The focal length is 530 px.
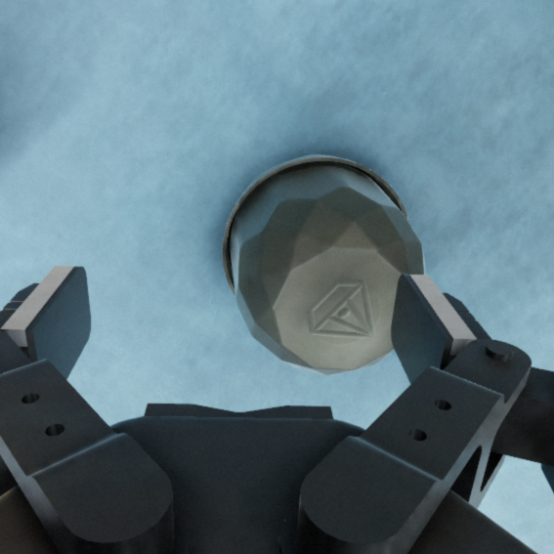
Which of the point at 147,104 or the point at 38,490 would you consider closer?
the point at 38,490

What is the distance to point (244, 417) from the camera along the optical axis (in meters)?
0.086

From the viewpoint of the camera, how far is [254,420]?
8.5 cm

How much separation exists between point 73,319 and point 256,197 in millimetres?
102

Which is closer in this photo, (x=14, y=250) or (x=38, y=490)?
(x=38, y=490)

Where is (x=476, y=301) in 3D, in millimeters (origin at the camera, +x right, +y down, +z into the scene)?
(99, 12, 268)

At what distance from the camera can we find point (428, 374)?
8.9 cm

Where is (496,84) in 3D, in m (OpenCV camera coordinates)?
(0.092, -0.081, 0.226)

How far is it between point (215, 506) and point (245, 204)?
6.45 inches

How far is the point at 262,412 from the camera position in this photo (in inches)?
3.48

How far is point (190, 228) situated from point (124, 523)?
19.1cm

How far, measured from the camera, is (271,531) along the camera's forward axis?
0.066 metres

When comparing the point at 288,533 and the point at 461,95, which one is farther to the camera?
the point at 461,95

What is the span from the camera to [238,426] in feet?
0.273

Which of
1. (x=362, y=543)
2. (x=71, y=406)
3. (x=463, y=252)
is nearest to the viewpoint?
(x=362, y=543)

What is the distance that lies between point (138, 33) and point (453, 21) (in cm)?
12.5

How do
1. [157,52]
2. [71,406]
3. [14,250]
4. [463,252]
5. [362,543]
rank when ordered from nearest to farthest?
[362,543] < [71,406] < [157,52] < [14,250] < [463,252]

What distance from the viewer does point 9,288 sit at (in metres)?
0.243

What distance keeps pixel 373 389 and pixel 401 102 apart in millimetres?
146

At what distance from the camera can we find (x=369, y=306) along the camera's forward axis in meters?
0.180

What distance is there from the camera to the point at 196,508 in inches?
2.69

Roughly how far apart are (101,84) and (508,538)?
20.7 centimetres

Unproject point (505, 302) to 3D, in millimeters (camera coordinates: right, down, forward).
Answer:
(114, 13, 270)
